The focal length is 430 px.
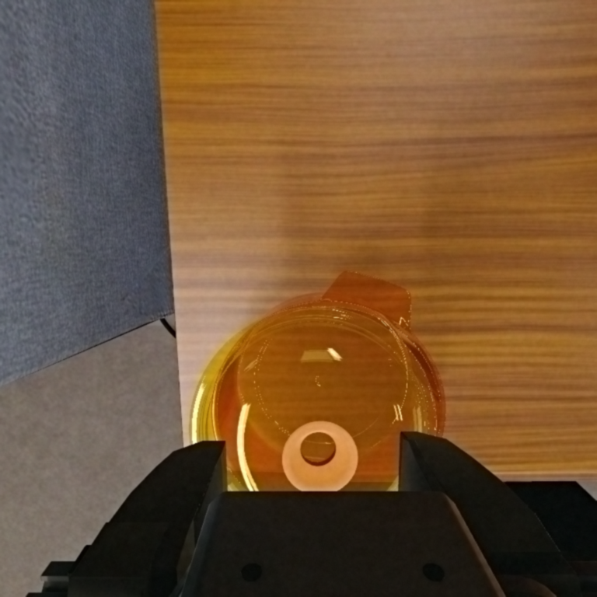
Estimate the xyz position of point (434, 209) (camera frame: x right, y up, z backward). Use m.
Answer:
(0.057, 0.037, -0.181)

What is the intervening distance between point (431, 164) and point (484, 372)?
0.308ft

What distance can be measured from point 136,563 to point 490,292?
166 mm

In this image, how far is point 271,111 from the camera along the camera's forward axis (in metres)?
0.18

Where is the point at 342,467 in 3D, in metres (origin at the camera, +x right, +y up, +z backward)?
(0.014, -0.053, -0.134)

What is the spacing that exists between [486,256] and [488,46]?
3.28 inches

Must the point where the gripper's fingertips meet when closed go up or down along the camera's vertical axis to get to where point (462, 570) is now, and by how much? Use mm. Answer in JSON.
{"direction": "up", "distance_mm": 23}

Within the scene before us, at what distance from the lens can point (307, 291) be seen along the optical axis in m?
0.19

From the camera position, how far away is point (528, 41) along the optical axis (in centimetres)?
17.0

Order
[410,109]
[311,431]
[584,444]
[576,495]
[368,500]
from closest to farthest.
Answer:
[368,500], [311,431], [410,109], [584,444], [576,495]

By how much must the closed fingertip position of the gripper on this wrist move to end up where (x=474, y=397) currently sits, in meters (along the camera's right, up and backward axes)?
(0.076, 0.003, -0.077)

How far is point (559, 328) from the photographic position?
0.19 metres

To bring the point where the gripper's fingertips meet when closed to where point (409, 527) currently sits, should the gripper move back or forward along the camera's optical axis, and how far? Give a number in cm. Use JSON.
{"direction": "back", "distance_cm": 7.3}

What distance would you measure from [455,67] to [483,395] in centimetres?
13.9

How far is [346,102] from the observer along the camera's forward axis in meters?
0.17

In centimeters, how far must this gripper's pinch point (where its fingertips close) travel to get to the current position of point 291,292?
8.7

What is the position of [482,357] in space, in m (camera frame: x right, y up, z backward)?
(0.081, -0.026, -0.191)

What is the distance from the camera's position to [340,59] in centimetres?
17.2

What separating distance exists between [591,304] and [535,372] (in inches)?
1.48

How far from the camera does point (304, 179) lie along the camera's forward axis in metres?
0.18

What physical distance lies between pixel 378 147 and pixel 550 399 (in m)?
0.14

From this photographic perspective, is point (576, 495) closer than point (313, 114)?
No

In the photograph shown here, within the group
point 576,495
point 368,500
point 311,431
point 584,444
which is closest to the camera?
point 368,500

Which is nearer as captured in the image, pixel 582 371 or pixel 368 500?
pixel 368 500

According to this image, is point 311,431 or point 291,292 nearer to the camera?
point 311,431

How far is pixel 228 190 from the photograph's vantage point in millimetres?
182

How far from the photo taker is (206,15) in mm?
171
